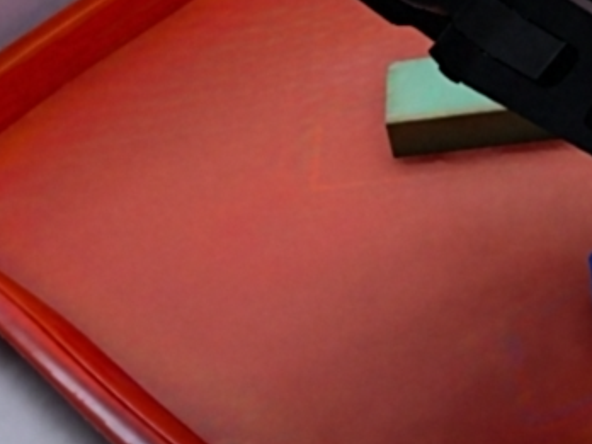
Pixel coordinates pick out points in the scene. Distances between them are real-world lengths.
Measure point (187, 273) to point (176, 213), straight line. around 2.7 cm
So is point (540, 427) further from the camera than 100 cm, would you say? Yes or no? no
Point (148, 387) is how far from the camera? around 49.7 cm
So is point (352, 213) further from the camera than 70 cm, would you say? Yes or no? no
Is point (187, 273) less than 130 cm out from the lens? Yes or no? yes
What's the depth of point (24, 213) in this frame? around 56.2 cm
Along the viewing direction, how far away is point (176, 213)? around 54.7 cm
